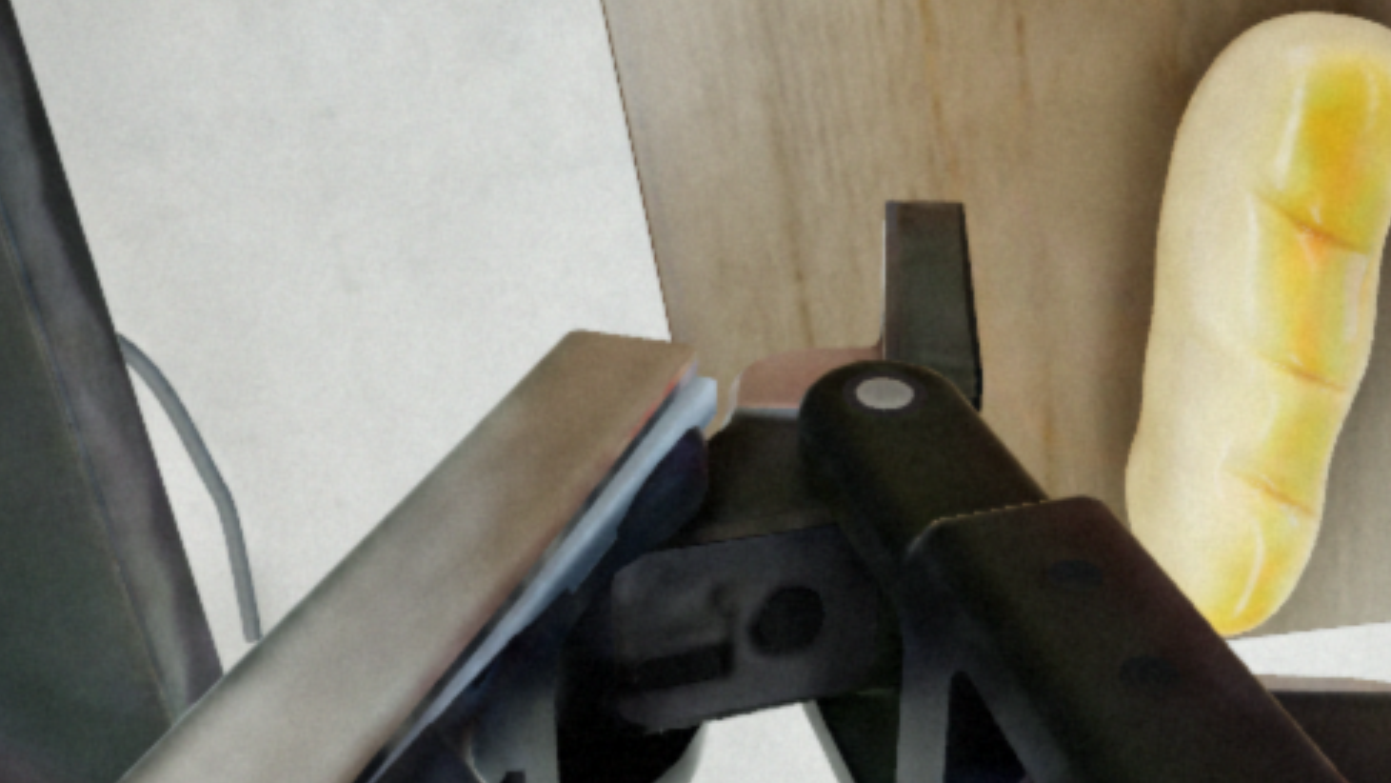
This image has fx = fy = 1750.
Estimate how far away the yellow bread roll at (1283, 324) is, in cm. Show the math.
Actual size ≈ 3.2 cm
Endpoints: (1154, 294), (1370, 344)
Size in the image = √((1370 − 1154)² + (344 − 294)²) = 222 px
Depth = focal length × actual size ÷ size in the image = 1750 × 3.2 ÷ 222 = 25.2 cm
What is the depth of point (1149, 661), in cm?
8.8
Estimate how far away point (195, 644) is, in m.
0.242
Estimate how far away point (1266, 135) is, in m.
0.241
